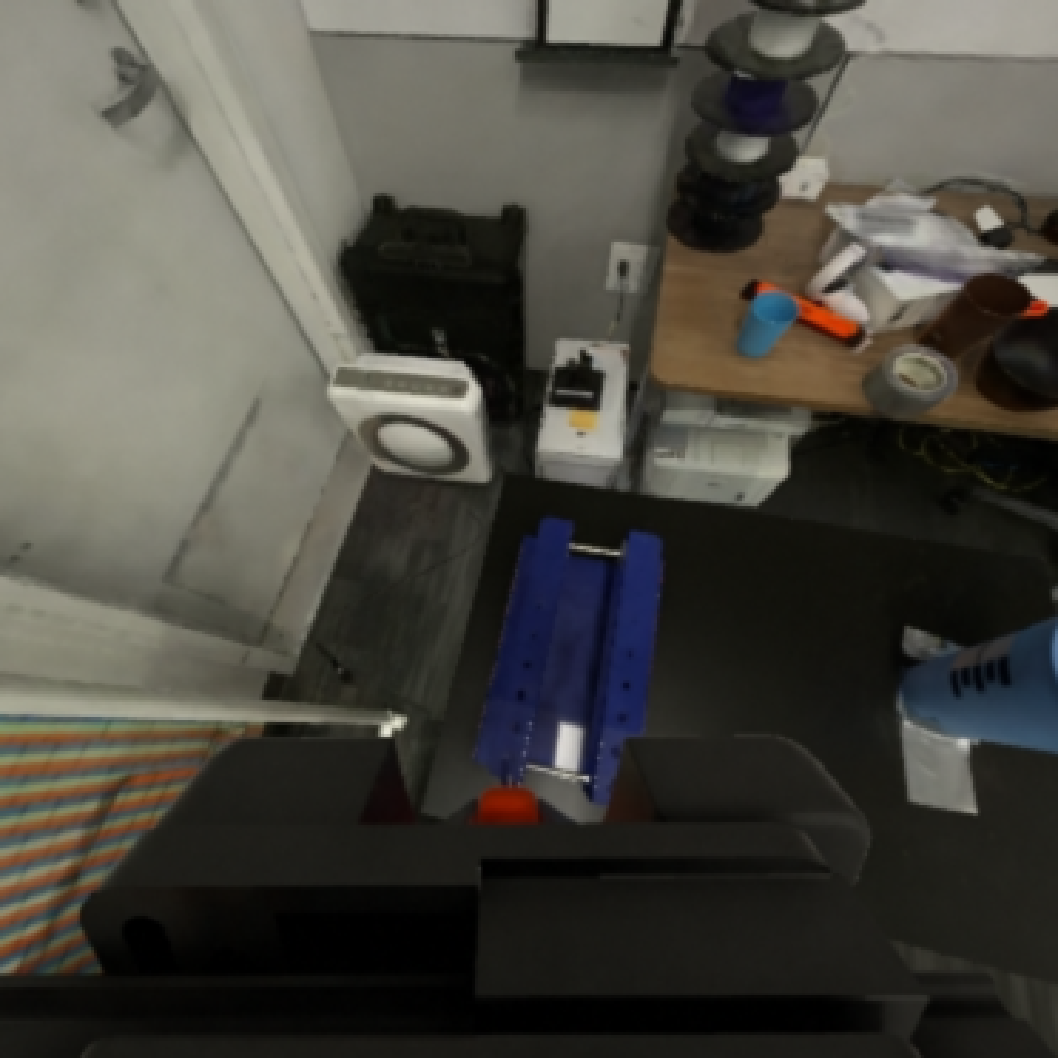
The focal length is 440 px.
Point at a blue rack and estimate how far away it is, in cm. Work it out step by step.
Position in the image: (578, 686)
Opposite edges: (500, 640), (651, 675)
Size in pixels = √((651 − 500)² + (675 − 640)²) = 155 px
Actual size ≈ 12.1 cm
Distance = focal length × actual size / size in pixels = 440 × 12.1 / 155 = 34.3 cm
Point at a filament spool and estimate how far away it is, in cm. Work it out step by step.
Position in the image: (695, 186)
Opposite edges: (677, 184), (778, 200)
Size in pixels = √((778 − 677)² + (200 − 184)²) = 102 px
Actual size ≈ 19.4 cm
Distance = focal length × actual size / size in pixels = 440 × 19.4 / 102 = 83.7 cm
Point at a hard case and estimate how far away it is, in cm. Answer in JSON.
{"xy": [396, 260], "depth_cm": 115.9}
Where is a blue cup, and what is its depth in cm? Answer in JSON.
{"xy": [1005, 684], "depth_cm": 27.4}
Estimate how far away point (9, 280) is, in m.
0.656
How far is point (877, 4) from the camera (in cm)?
76.5
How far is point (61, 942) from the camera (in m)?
0.743
